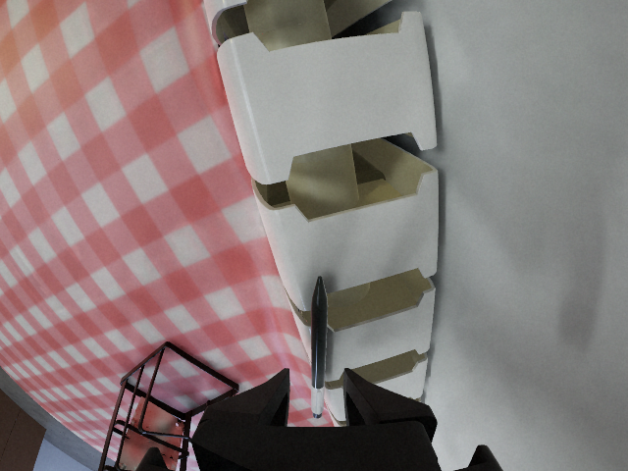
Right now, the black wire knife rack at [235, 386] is 24.9 cm from the gripper tips.
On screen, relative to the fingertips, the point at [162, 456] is lower.
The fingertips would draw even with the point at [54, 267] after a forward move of 9.1 cm.
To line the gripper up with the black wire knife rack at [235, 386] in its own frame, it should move 10.5 cm to the left and 14.3 cm down.
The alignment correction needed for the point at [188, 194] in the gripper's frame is 10.5 cm to the left and 10.1 cm up.
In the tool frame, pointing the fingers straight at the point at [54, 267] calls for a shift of 28.5 cm to the left and 3.2 cm up.
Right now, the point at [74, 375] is 43.3 cm from the gripper tips.
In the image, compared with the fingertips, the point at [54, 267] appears higher.
